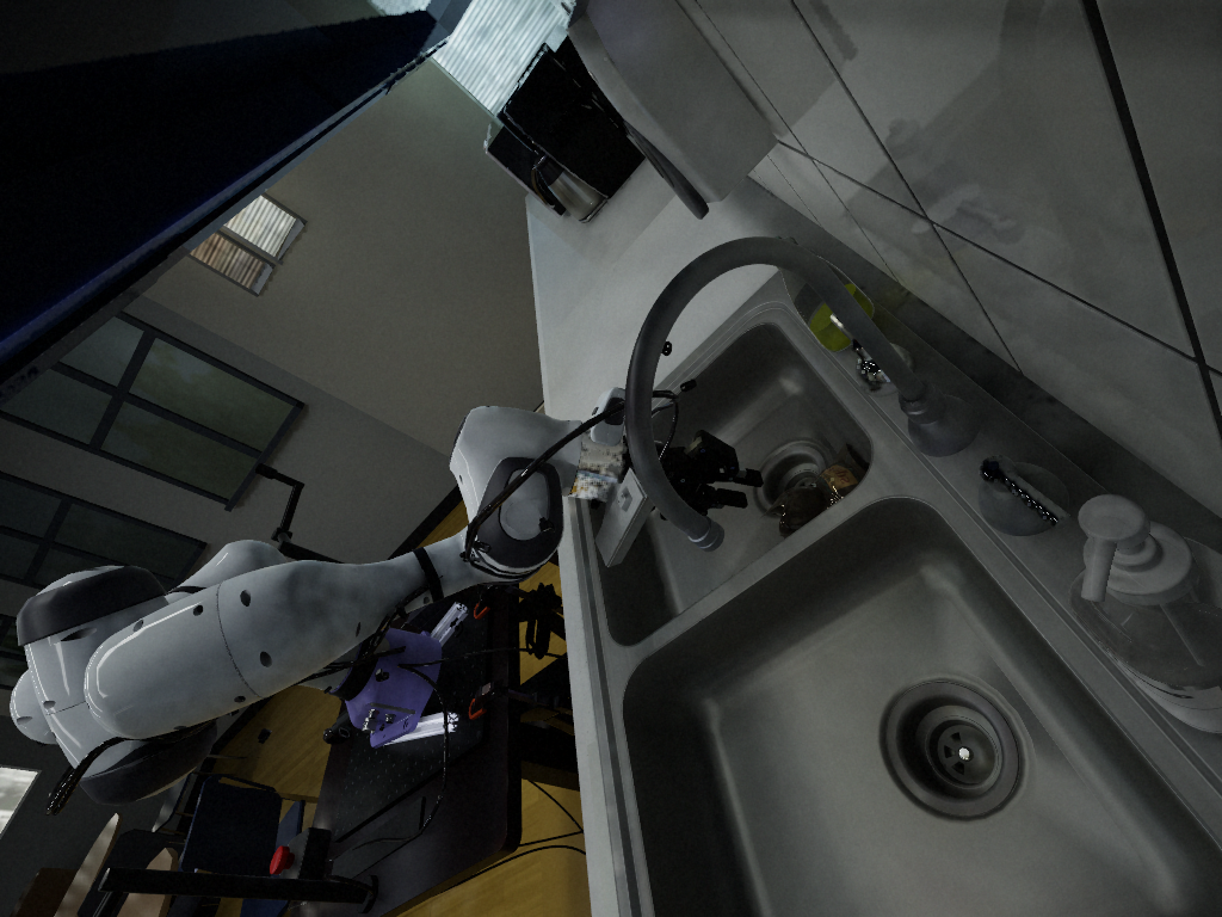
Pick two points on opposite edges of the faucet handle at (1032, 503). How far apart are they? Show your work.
Real size: about 6.8 cm
Endpoints: (985, 459), (1059, 528)
Size in pixels = sqrt((1059 - 985)^2 + (528 - 459)^2) = 101 px
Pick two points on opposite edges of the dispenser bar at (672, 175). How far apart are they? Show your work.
Real size: about 13.4 cm
Endpoints: (626, 120), (705, 215)
Size in pixels = sqrt((705 - 626)^2 + (215 - 120)^2) = 124 px
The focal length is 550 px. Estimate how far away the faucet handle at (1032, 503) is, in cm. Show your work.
Distance from the camera = focal length * real size / size in pixels = 550 * 6.8 / 101 = 37.0 cm
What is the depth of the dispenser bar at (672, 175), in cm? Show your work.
Distance from the camera = focal length * real size / size in pixels = 550 * 13.4 / 124 = 59.4 cm
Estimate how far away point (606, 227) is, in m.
1.53
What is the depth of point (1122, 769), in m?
0.42
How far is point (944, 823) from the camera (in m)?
0.49
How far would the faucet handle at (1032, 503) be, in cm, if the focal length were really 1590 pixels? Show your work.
Distance from the camera = focal length * real size / size in pixels = 1590 * 6.8 / 101 = 107.0 cm
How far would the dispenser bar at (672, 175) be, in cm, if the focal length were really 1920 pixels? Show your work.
Distance from the camera = focal length * real size / size in pixels = 1920 * 13.4 / 124 = 207.5 cm
